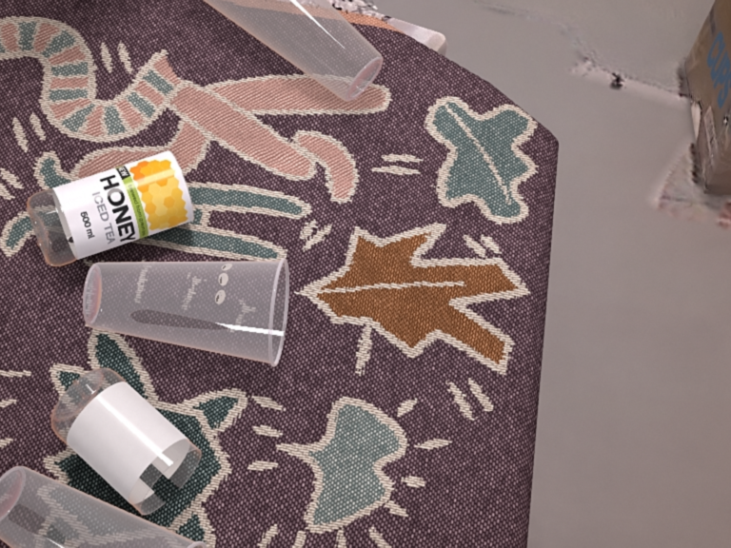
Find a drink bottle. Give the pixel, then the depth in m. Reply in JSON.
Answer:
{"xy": [105, 196], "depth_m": 1.024}

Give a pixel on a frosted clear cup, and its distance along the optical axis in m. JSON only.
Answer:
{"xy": [308, 30], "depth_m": 1.120}

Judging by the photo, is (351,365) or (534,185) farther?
(534,185)

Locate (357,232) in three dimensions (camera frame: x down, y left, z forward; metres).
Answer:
(-0.033, 0.006, 1.093)

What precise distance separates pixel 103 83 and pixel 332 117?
0.19m

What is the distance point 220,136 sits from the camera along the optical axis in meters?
1.13

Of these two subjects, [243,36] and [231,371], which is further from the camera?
[243,36]

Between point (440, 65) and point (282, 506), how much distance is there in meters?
0.42

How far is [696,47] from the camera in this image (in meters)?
2.04

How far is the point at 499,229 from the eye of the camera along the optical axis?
3.634 feet

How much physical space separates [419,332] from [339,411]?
9.1cm

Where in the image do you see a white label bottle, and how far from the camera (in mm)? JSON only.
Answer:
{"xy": [132, 439], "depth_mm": 932}

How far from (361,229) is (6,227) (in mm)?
279

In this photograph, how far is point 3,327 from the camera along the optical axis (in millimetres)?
1029

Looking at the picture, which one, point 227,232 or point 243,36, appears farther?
point 243,36

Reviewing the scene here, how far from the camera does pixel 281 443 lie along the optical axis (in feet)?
3.29

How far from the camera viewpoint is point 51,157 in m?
1.10

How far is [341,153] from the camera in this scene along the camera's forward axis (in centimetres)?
113.1

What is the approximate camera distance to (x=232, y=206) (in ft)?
3.59

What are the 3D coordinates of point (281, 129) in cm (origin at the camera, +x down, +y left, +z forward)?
(-11.9, 7.0, 113.6)
